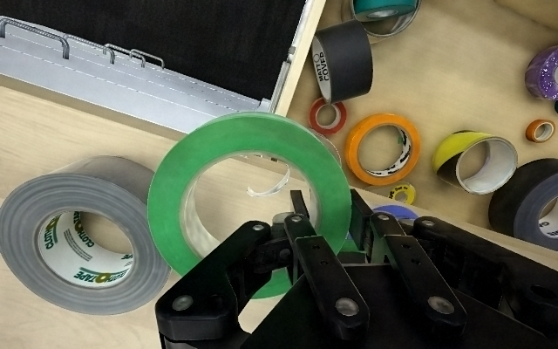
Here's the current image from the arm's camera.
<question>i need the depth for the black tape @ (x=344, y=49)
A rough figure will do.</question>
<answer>11 inches</answer>
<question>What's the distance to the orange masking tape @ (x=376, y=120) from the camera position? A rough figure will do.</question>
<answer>14 inches</answer>
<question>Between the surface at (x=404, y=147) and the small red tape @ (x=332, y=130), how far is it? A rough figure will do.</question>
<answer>5 inches</answer>
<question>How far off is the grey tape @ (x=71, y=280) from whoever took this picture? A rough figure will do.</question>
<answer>9 inches</answer>
